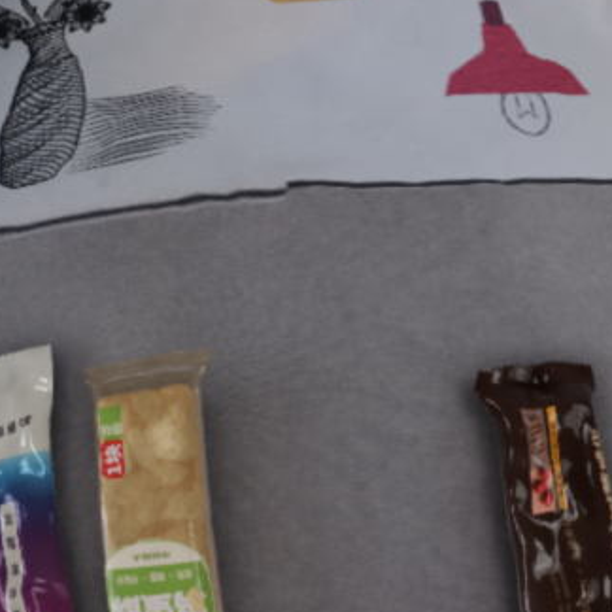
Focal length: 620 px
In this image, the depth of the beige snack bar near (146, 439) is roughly 0.21 m.
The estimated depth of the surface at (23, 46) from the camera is 0.32 m.
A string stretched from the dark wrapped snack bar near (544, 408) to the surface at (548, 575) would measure 0.06 m.
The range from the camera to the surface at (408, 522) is 0.22 m.
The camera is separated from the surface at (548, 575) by 0.20 m.
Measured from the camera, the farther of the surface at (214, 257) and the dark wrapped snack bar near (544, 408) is the surface at (214, 257).
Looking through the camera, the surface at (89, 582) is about 0.22 m away.
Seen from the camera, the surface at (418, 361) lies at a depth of 0.25 m.
